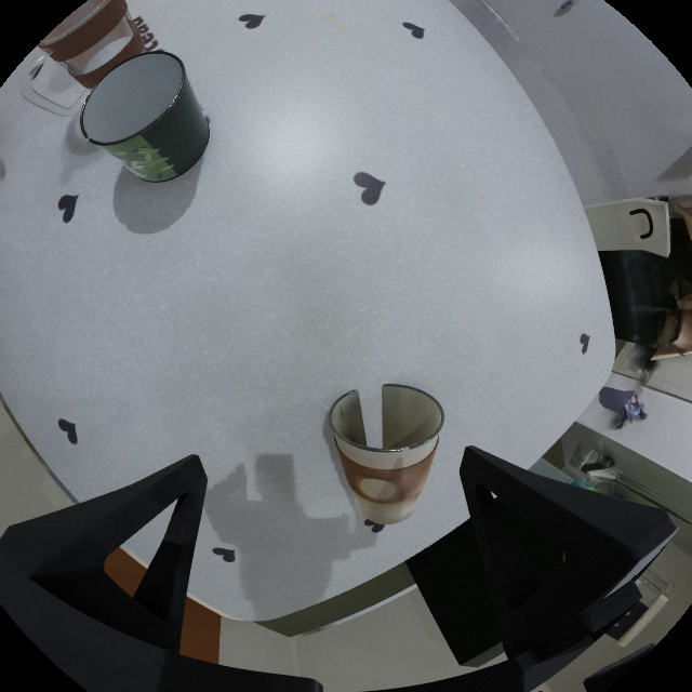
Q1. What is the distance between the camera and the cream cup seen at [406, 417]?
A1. ~244 mm

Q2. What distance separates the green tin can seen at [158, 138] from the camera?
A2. ~120 mm

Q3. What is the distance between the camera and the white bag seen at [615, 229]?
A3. ~554 mm

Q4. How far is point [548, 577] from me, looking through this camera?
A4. ~706 mm

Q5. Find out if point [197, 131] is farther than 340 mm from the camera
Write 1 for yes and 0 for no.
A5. 0

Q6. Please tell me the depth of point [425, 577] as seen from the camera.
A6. ~1033 mm

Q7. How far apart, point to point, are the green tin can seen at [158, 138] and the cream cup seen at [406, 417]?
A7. ~274 mm

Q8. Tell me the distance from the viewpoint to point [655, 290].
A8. ~538 mm

